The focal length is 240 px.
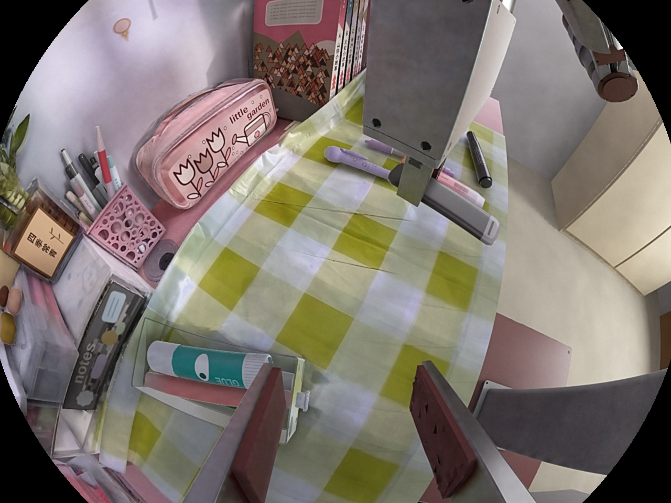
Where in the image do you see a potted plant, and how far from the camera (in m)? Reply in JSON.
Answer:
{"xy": [63, 233], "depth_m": 0.126}

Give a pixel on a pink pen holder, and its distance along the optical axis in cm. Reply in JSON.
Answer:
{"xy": [121, 227], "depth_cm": 19.6}

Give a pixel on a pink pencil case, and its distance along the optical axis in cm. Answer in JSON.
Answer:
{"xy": [232, 120], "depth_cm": 25.7}

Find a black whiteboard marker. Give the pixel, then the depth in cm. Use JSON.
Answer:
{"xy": [483, 181], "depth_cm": 28.2}

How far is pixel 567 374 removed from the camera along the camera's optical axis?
0.47 metres

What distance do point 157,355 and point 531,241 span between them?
155.9 cm

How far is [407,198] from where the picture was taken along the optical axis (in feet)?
0.67

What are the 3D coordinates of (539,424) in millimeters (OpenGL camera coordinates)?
(369, -313, -247)

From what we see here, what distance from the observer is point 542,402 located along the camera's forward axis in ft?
0.90

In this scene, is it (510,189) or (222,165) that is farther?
(510,189)

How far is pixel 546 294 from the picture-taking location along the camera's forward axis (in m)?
0.92

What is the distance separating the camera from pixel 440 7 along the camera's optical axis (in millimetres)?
45

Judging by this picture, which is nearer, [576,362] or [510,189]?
[576,362]

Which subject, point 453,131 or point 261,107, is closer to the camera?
point 453,131

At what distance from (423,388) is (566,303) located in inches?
59.44

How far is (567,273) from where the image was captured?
0.97m

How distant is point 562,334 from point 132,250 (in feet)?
5.23

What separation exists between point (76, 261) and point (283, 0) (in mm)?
416

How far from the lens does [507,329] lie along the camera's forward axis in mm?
562

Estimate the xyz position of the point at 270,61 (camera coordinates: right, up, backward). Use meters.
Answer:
(-0.105, 0.306, -0.296)

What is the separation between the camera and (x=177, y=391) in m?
0.15
